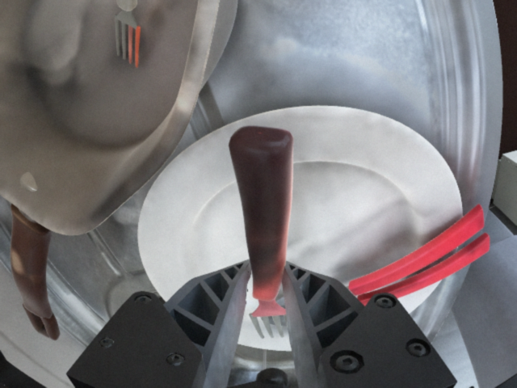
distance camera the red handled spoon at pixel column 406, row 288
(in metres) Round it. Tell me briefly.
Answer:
Approximately 0.15 m.
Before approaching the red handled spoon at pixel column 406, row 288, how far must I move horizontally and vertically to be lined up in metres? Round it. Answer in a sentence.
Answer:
Slide 0.10 m to the right and 0.04 m down.
